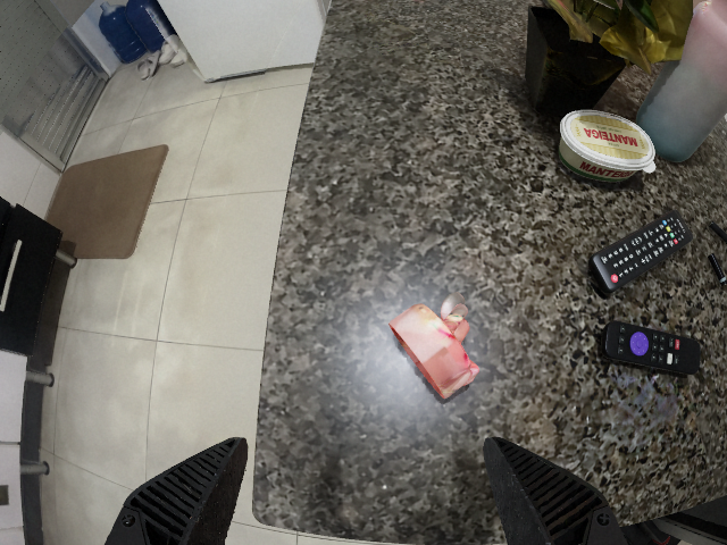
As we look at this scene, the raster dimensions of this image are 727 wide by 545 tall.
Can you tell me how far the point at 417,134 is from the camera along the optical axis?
0.434m

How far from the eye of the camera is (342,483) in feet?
1.032

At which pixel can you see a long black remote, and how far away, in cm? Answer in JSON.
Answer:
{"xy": [644, 244], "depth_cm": 32.5}

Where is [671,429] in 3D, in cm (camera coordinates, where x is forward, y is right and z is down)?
(27.5, 33.3, 17.0)

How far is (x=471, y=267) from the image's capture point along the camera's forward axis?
1.210 feet

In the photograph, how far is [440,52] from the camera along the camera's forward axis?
0.484 meters

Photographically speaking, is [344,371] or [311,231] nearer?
[344,371]

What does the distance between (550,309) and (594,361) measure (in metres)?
0.073

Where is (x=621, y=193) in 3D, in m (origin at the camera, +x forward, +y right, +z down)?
(0.371, 0.318, -0.097)

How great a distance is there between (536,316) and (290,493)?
0.995 ft

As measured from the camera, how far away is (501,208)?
1.267 feet

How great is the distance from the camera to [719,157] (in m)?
0.366

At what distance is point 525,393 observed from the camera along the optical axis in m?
0.319

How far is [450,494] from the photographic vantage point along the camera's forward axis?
11.71 inches

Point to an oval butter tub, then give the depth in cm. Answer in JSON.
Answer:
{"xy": [602, 173], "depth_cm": 35.9}

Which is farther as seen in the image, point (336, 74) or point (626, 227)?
point (336, 74)

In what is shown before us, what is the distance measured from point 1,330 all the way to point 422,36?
1625 mm

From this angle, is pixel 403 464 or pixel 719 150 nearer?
pixel 403 464

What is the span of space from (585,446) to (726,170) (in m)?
0.478
